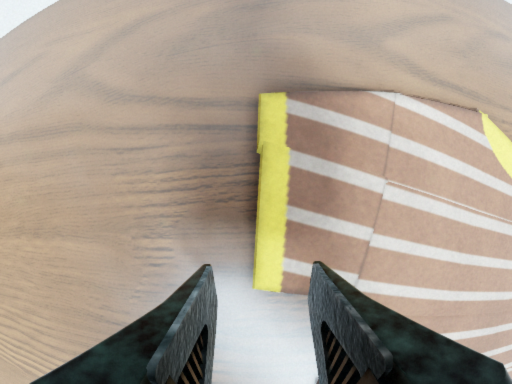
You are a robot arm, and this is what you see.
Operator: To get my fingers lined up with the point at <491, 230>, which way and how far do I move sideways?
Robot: The sideways correction needed to align the end effector with the point at <491, 230> is 163 mm right.
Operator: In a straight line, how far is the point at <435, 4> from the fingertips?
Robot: The point at <435, 4> lies roughly 232 mm from the fingertips.
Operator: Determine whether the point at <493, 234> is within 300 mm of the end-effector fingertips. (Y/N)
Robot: Y.
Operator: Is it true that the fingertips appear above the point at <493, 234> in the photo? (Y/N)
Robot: N.
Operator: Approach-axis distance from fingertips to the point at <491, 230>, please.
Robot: To be level with the point at <491, 230>, the gripper must still advance 25 mm.
